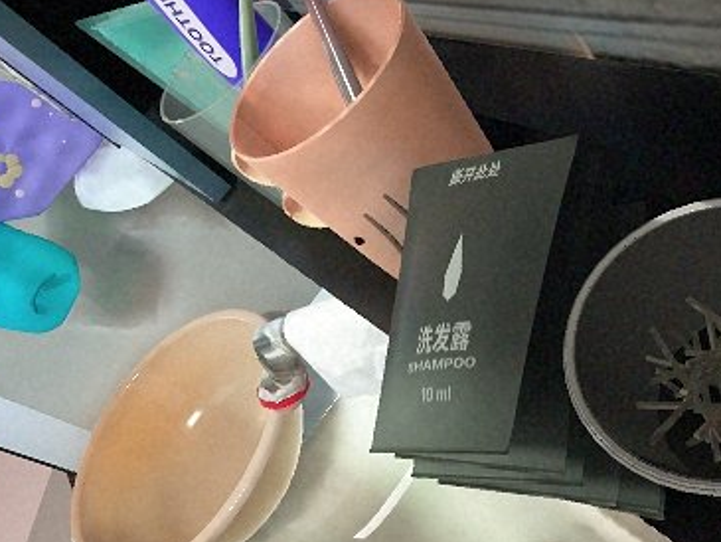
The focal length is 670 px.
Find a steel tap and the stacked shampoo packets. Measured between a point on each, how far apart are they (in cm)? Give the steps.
Steel tap: pixel (287, 364), depth ≈ 48.8 cm
Stacked shampoo packets: pixel (435, 343), depth ≈ 19.2 cm
Gap across the image ≈ 12.4 cm
Depth gap = 48.8 − 19.2 = 29.6 cm
Straight-line distance = √(gap across the image² + depth gap²) = √(12.4² + 29.6²) = 32.1 cm
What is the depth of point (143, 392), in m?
0.822
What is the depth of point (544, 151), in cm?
19.8
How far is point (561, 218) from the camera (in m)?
0.197
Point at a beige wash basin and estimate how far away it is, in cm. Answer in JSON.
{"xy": [162, 503], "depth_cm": 78.8}
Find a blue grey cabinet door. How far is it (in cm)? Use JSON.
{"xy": [28, 50], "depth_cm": 34.4}
